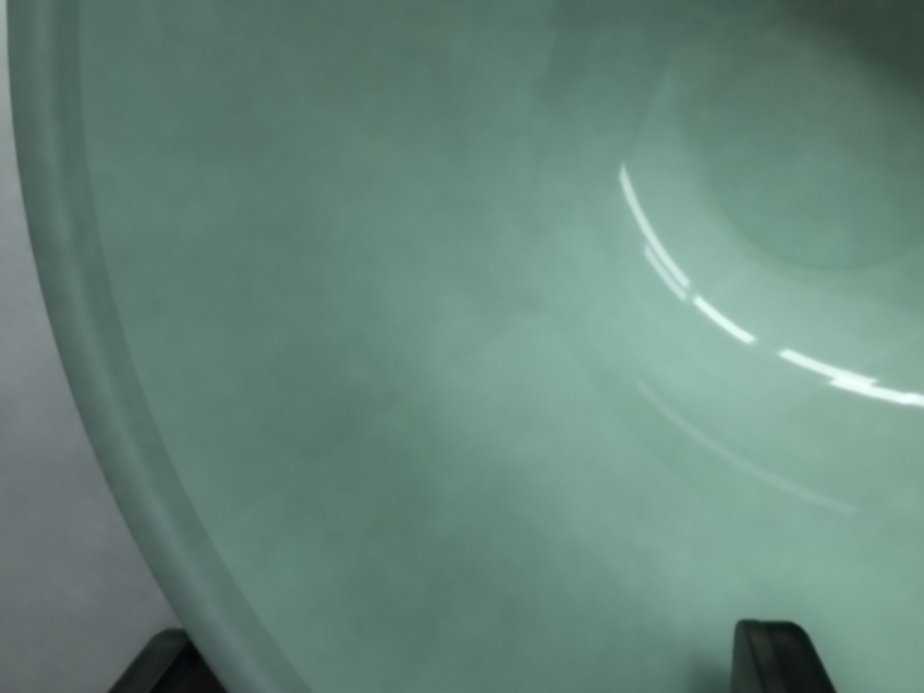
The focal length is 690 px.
1. how to center the jaws on point x=668, y=333? left or right, up or down, how much
I need it in millimeters.
28 to the right, 19 up
2. How much left-right adjustment before the fingers are lined up with point x=569, y=437? I need it in millimeters.
11 to the right
3. Point x=668, y=333 is how far from the camera? I need it in millimeters. Digits only.
122
